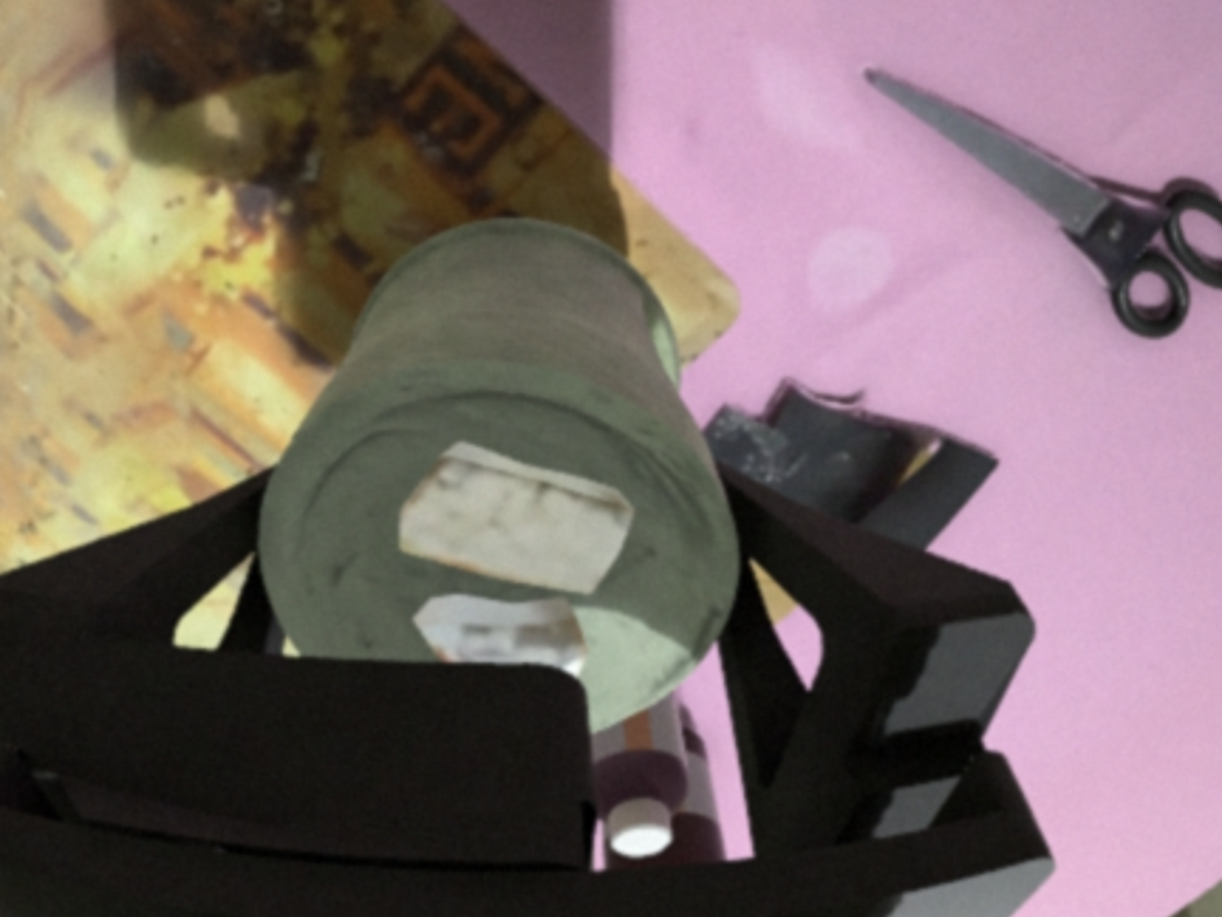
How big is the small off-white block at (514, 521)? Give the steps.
Real size ≈ 3.2 cm
Edges: (416, 491), (619, 553)
Size in pixels = √((619 - 416)² + (553 - 491)²) = 212 px
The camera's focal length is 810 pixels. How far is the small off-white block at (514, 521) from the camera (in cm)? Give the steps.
Distance from the camera = focal length × real size / size in pixels = 810 × 3.2 / 212 = 12.2 cm
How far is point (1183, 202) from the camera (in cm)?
19.8
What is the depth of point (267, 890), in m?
0.051
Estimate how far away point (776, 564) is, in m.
0.111
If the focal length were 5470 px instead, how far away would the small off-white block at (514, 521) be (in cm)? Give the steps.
Distance from the camera = focal length × real size / size in pixels = 5470 × 3.2 / 212 = 82.6 cm
